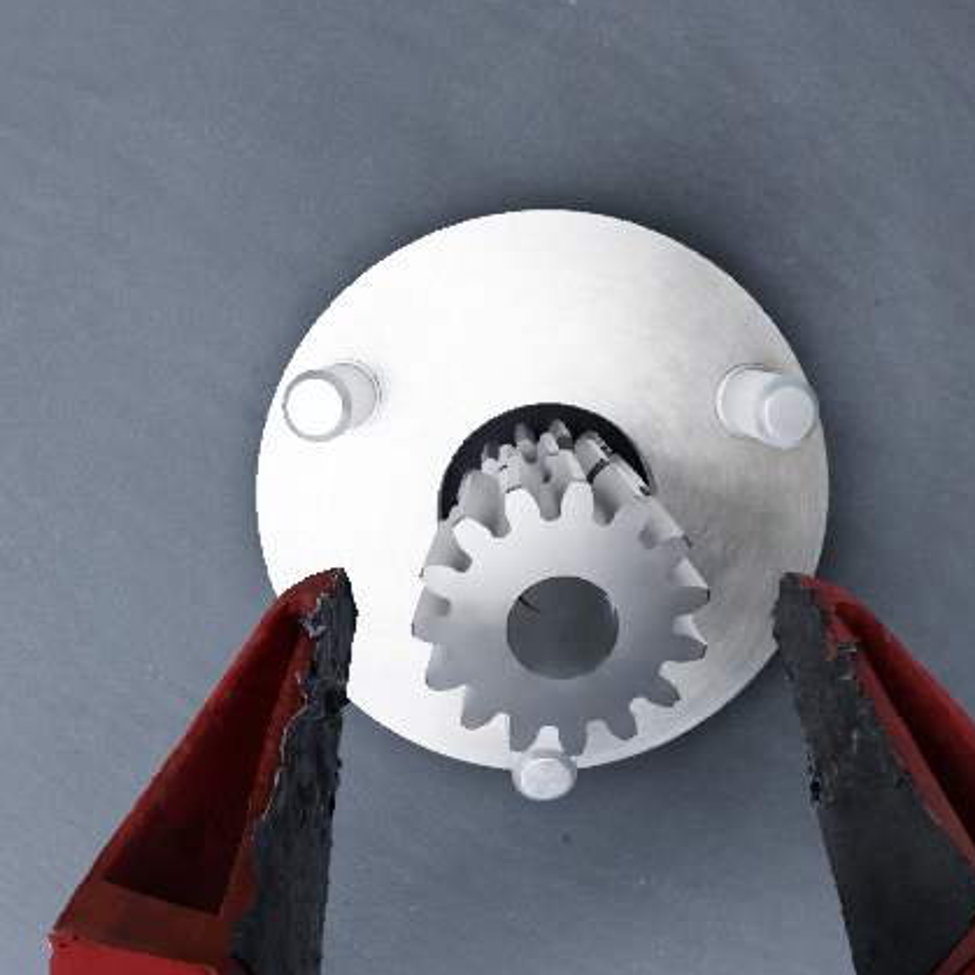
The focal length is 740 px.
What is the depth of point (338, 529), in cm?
17.1
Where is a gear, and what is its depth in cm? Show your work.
Position in the image: (466, 622)
Opposite edges: (460, 498), (633, 700)
Apparent size = √((633 − 460)² + (700 − 498)²) = 266 px
Real size ≈ 3.9 cm
Depth = focal length × real size ÷ apparent size = 740 × 3.9 ÷ 266 = 10.8 cm
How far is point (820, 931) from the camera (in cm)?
19.7
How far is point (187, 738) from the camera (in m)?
0.065
